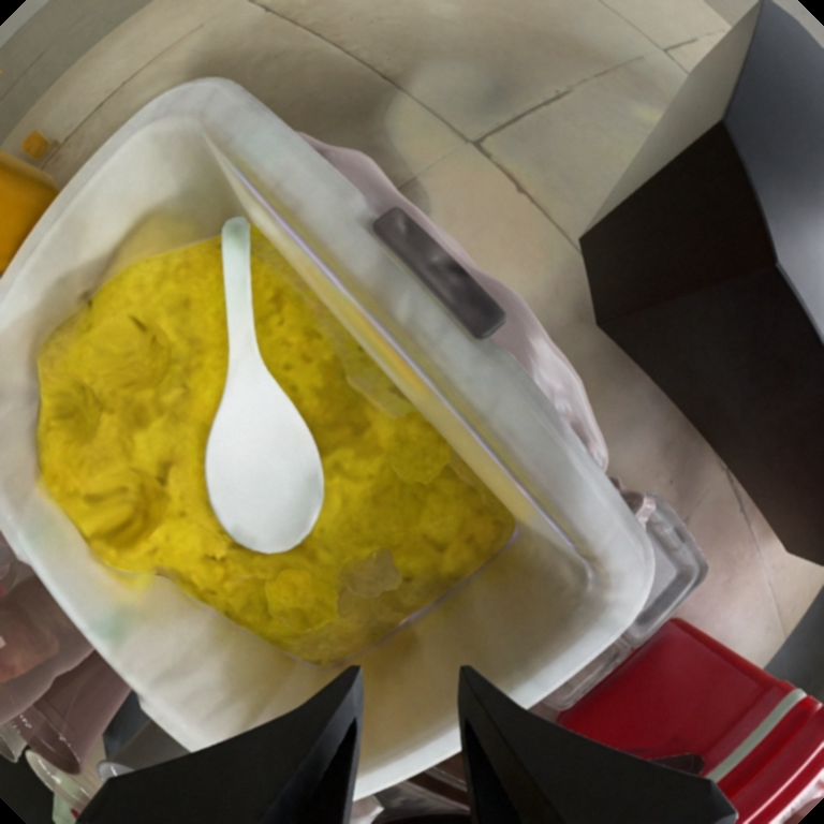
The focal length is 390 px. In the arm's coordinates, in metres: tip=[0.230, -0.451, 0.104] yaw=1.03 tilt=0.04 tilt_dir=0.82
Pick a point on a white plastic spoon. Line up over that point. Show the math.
White plastic spoon: pixel (241, 467)
Where the gripper would land: (401, 533)
Error right in the picture: about -0.087 m
Error up in the picture: about 0.040 m
Picture right, in the arm's axes = (cos(yaw), sin(yaw)) = (cos(1.03), sin(1.03)) = (0.515, 0.857)
Picture up, in the arm's axes = (-sin(yaw), cos(yaw)) = (-0.857, 0.515)
Move = error right * picture right + error up * picture up = -0.087 * (0.515, 0.857) + 0.040 * (-0.857, 0.515) = (-0.079, -0.054) m
New position = tip + move = (0.230, -0.451) + (-0.079, -0.054) = (0.151, -0.505) m
Distance to move = sqrt((-0.079)^2 + (-0.054)^2) = 0.096 m
Lined up to begin with (within 0.02 m)? 0.096 >= 0.02, so no
